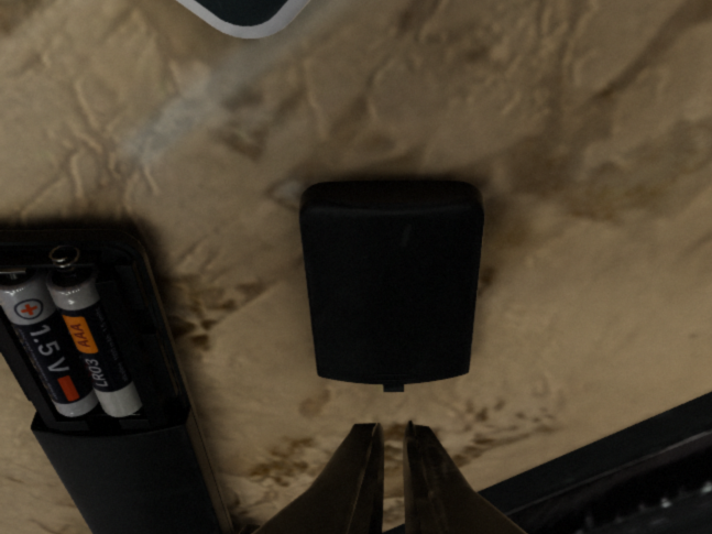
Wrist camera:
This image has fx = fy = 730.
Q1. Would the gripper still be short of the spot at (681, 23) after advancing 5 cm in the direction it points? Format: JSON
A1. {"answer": false}

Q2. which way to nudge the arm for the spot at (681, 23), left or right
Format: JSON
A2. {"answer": "right"}

